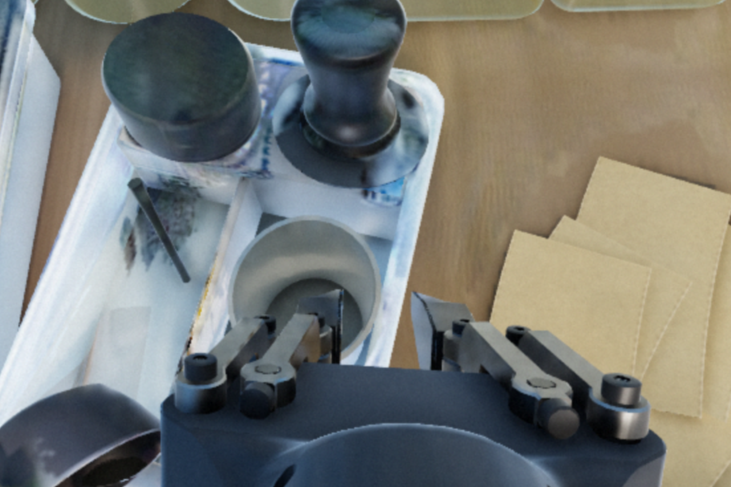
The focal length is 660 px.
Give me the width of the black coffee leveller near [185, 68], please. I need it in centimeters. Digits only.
5.9
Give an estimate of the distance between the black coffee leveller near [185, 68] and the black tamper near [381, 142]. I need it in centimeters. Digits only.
8.6
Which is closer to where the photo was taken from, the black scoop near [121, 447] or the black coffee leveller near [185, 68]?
black scoop
